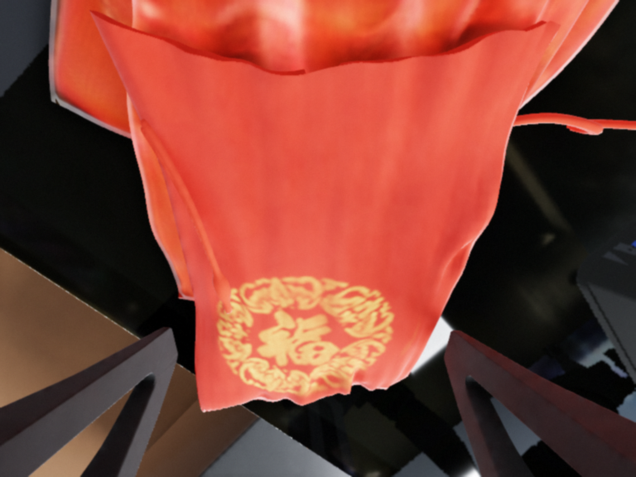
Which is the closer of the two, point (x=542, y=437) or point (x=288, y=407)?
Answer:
point (x=542, y=437)
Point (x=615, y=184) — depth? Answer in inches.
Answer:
5.0
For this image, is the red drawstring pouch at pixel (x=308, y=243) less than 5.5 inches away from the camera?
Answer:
yes
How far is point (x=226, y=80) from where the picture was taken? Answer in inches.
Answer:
2.2
